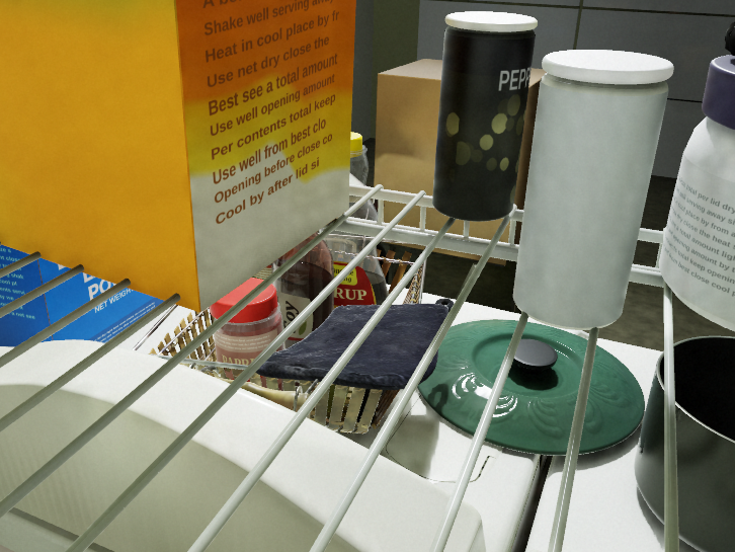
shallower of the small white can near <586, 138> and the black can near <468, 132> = The small white can
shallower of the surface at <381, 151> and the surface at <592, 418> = The surface at <592, 418>
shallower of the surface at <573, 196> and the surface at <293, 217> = The surface at <573, 196>
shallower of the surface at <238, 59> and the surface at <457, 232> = The surface at <238, 59>
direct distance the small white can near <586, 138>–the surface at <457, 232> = 2.047 m
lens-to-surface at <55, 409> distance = 0.490 m
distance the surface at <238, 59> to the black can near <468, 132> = 0.114 m
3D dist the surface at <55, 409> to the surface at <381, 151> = 1.853 m
